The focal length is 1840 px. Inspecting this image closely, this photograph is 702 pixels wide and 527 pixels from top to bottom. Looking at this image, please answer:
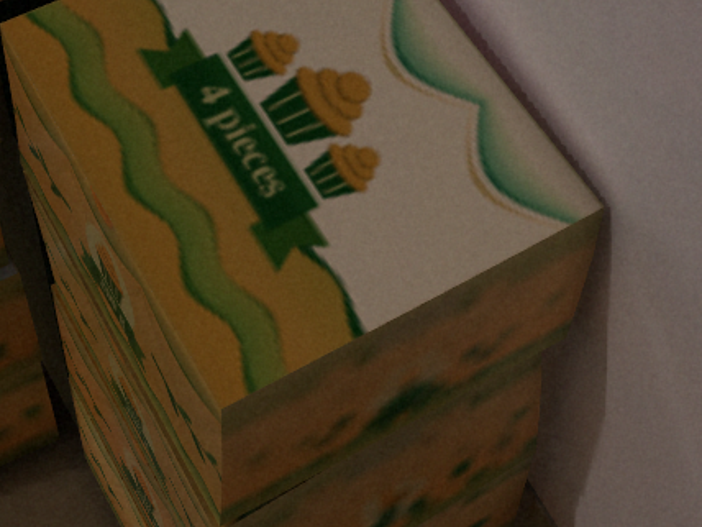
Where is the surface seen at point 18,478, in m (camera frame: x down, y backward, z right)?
(0.089, -0.761, -0.138)

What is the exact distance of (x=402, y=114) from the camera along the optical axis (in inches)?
20.29

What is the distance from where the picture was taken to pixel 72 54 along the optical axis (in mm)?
523

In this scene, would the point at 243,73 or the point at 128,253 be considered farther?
the point at 243,73

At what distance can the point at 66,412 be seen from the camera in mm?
778

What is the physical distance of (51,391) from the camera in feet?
2.570

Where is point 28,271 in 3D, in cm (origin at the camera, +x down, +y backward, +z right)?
(0.3, -70.8, -12.5)

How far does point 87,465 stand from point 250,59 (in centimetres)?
29.2

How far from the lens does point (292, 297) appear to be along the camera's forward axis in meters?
0.483

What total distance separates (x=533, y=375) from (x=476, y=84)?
0.332 feet

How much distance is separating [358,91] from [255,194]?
4.5 cm

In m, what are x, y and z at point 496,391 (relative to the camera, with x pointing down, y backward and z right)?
(0.039, -0.565, 0.044)

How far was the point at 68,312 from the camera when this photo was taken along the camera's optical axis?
0.641 meters

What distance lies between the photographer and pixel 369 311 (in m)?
0.481

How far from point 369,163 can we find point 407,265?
34 mm

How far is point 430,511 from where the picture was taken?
0.599 meters

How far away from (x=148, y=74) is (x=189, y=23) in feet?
0.071

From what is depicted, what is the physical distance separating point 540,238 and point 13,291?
0.782ft

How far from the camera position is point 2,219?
0.715m
